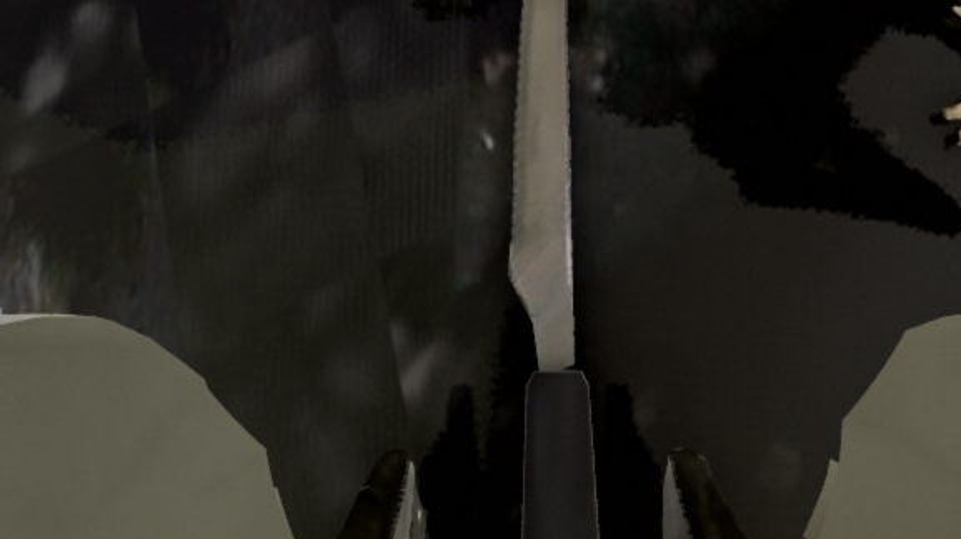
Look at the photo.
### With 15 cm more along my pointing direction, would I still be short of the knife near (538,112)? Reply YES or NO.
NO

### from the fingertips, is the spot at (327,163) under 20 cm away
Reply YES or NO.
YES

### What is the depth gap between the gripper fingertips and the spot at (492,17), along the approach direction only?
9.7 cm

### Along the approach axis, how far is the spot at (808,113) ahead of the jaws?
7.9 cm

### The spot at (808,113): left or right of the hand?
right

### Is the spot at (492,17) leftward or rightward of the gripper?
left

